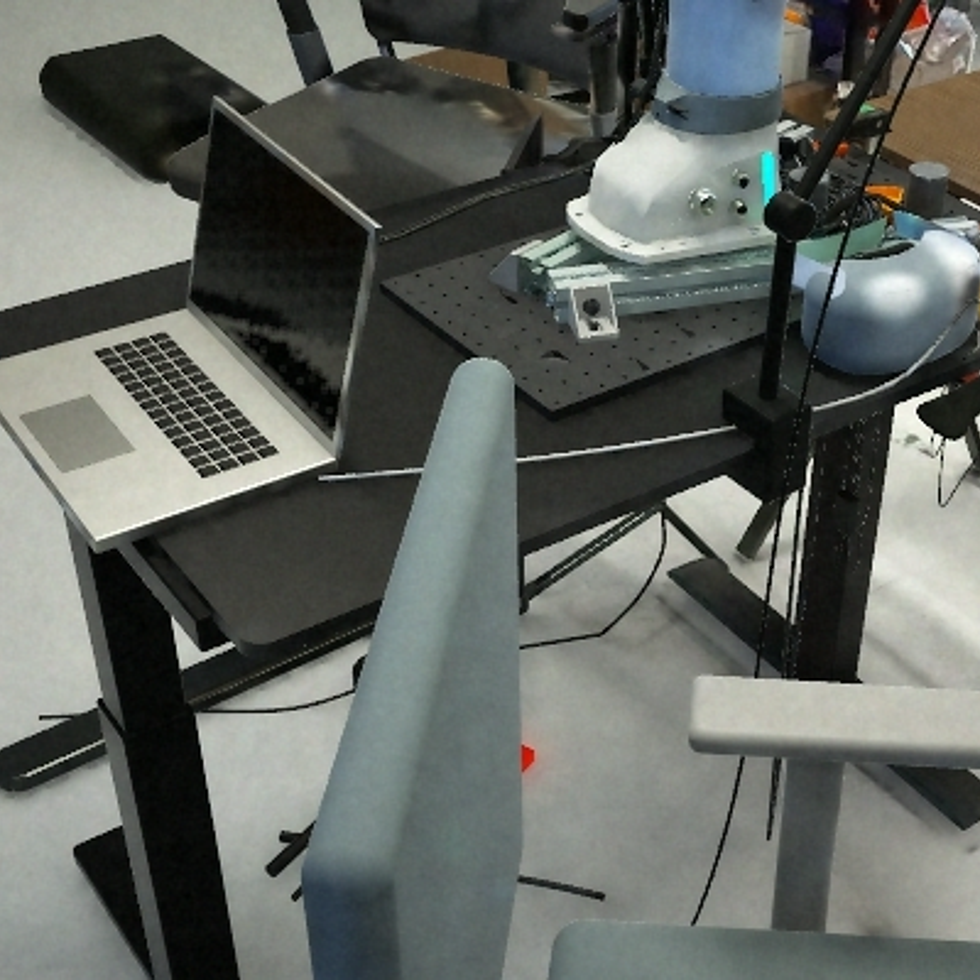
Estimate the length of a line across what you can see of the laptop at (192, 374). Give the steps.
Real span: about 33.7 cm
Endpoints: (67, 514), (349, 201)
Apparent span = sqrt((349 - 67)^2 + (514 - 201)^2) = 421 px
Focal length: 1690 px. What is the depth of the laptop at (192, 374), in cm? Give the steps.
Distance = focal length * real span / apparent span = 1690 * 33.7 / 421 = 135.3 cm
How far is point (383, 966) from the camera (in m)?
0.735
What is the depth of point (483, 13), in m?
2.644
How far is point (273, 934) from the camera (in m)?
1.930
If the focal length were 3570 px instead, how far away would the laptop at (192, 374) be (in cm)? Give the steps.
Distance = focal length * real span / apparent span = 3570 * 33.7 / 421 = 285.8 cm
